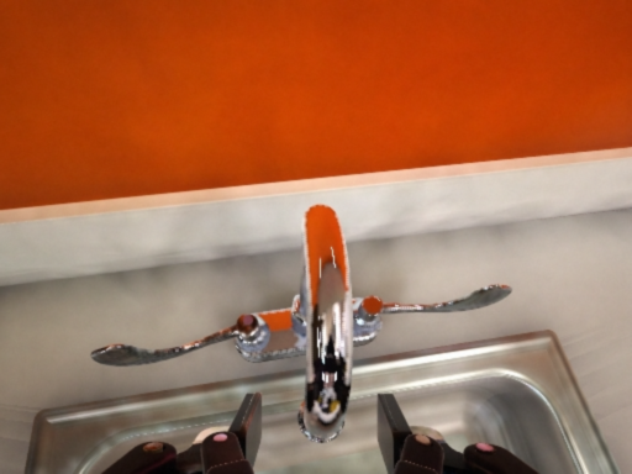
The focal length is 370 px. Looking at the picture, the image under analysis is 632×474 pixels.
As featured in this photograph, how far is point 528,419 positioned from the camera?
369mm

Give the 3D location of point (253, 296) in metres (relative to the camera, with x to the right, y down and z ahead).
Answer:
(-0.063, 0.060, 0.371)

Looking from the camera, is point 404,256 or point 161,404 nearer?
point 161,404

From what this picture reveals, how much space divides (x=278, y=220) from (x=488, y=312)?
0.232m

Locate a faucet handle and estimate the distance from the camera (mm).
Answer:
(112, 357), 245 mm

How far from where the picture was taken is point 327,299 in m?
0.123

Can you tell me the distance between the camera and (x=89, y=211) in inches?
11.41

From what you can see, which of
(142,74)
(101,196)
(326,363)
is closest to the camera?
(326,363)

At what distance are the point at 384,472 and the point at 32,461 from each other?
1.074 ft

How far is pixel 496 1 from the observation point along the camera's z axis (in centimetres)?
20.2

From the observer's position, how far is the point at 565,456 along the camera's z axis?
12.82 inches

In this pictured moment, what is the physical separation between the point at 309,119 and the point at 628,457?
39.3 cm

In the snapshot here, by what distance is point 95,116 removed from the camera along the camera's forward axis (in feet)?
0.743

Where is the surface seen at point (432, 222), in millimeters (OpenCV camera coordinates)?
(125, -15, 395)

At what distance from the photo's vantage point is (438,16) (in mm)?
205

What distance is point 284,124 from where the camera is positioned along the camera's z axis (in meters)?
0.256

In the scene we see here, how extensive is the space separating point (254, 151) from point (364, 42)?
10.9cm

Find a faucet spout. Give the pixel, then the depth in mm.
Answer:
(317, 252), 132 mm

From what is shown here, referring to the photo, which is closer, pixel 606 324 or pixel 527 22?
pixel 527 22
